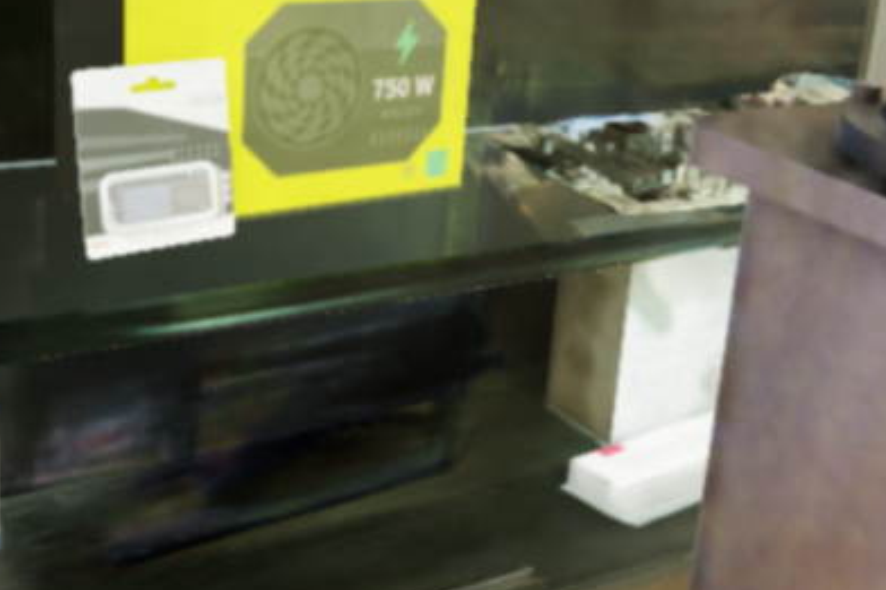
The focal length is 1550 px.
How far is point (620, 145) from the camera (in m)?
1.203
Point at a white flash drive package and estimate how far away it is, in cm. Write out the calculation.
Location: (184, 172)
Edge pixels: (147, 63), (163, 246)
Span in the image = √((163 − 147)² + (246 − 63)²) = 184 px
Physical span ≈ 11.0 cm
Depth = focal length × physical span ÷ span in the image = 1550 × 11.0 ÷ 184 = 92.7 cm
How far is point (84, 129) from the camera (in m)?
0.888
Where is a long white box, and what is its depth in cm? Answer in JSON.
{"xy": [636, 473], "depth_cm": 122.2}
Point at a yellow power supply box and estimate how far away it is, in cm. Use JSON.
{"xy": [331, 30], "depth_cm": 99.0}
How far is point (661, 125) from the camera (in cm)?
128.3
